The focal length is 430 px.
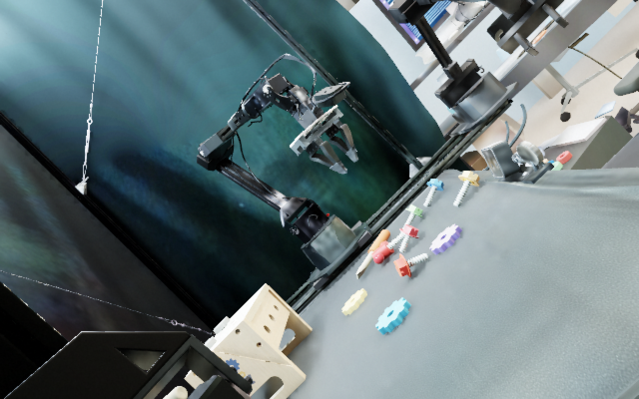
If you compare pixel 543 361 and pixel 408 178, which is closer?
pixel 543 361

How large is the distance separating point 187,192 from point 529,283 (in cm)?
105.0

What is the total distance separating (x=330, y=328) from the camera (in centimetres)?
73.2

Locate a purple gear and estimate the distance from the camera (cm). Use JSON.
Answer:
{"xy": [440, 240], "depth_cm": 60.2}

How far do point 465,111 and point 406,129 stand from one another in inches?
8.88

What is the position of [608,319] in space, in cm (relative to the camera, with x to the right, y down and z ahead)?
(17.8, 7.4, 26.4)

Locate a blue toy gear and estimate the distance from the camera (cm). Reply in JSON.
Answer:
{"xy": [388, 324], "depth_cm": 51.4}

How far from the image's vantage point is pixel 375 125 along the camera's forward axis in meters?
1.195

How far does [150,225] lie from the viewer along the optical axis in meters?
1.249

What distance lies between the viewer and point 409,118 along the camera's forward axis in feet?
4.118

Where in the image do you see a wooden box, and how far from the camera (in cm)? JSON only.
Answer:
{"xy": [267, 324], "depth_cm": 68.6}

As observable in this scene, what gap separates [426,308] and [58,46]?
129.7 centimetres

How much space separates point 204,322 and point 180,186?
40.4 cm

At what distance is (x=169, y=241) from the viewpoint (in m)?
1.250

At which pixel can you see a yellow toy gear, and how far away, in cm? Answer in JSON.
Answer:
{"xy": [352, 305], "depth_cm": 69.9}

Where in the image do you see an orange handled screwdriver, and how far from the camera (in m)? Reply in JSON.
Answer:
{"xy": [384, 236], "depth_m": 0.904}

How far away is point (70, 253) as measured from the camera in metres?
1.022

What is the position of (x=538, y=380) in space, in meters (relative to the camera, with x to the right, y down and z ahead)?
(0.139, 0.115, 0.270)

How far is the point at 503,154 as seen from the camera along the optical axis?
0.581 m

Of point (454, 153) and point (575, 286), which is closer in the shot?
point (575, 286)

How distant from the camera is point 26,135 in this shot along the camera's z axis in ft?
4.105

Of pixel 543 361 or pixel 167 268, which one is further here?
pixel 167 268
